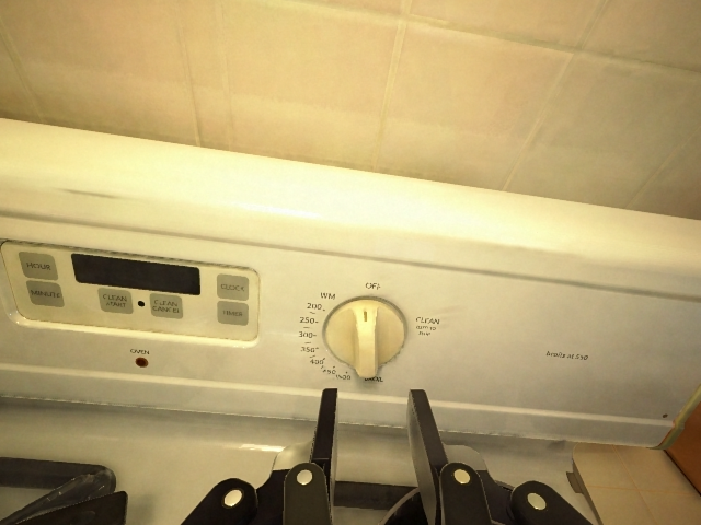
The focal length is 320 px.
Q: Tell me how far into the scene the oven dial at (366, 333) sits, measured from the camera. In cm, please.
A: 18.3 centimetres
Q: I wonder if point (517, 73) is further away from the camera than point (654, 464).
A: No
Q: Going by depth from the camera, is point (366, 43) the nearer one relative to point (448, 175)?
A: Yes
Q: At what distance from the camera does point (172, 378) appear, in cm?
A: 21.5 centimetres
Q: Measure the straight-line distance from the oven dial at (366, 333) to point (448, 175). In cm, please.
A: 15.1 centimetres
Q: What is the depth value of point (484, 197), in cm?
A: 21.3 centimetres
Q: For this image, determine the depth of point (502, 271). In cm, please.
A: 19.1 centimetres
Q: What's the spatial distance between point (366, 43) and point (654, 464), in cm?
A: 51.5 centimetres
